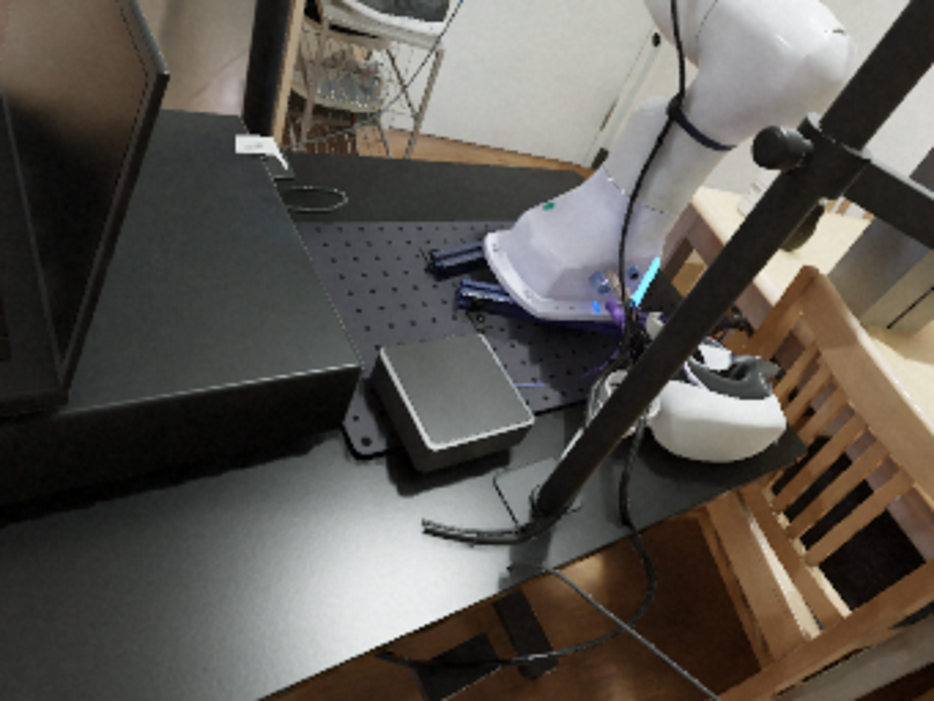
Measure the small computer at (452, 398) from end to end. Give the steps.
True size ≈ 12.5 cm
Endpoints: (425, 339), (480, 456)
Size in pixels = √((480 − 425)² + (456 − 339)²) = 129 px
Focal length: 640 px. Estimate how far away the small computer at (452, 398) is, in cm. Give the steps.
Depth = focal length × true size ÷ size in pixels = 640 × 12.5 ÷ 129 = 62.0 cm
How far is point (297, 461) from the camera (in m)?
0.530
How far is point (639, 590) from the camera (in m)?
1.508
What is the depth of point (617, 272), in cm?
75.6
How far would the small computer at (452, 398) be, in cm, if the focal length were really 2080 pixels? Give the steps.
Depth = focal length × true size ÷ size in pixels = 2080 × 12.5 ÷ 129 = 201.6 cm
